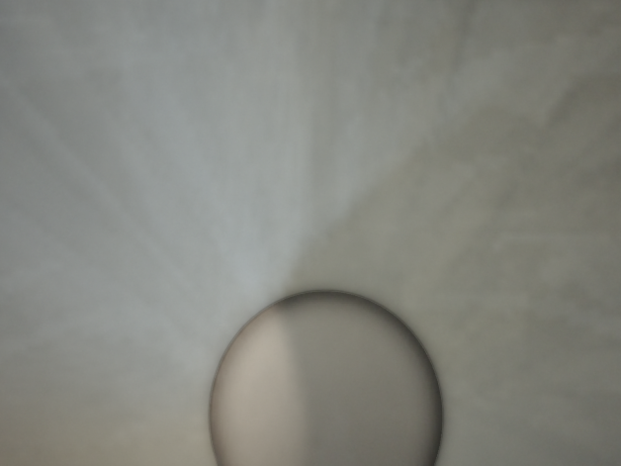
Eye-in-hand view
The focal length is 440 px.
Input: distance from camera to the spot at (123, 355)? (Unit: cm) No need to be exact.
Output: 7 cm
Input: How far is the spot at (246, 142) from me, looking through this camera? (Unit: cm) No need to be exact.
Output: 7 cm
Input: distance camera the spot at (591, 327)
(Unit: cm) No need to be exact.
Output: 6 cm
Input: What's the distance between the spot at (229, 345) and the spot at (123, 355)? (Unit: cm) No need to be exact.
Output: 5 cm
Input: Estimate depth: the spot at (229, 345). (Unit: cm) No need to be exact.
Output: 12 cm
Input: depth from camera for the spot at (394, 421)
(Unit: cm) No need to be exact.
Output: 11 cm
Input: what is distance between the spot at (394, 421) and the spot at (195, 357)
(Unit: cm) No need to be exact.
Output: 5 cm
Input: Now find how far the spot at (591, 327) is from the spot at (373, 374). (Unit: cm) No need to be exact.
Output: 7 cm
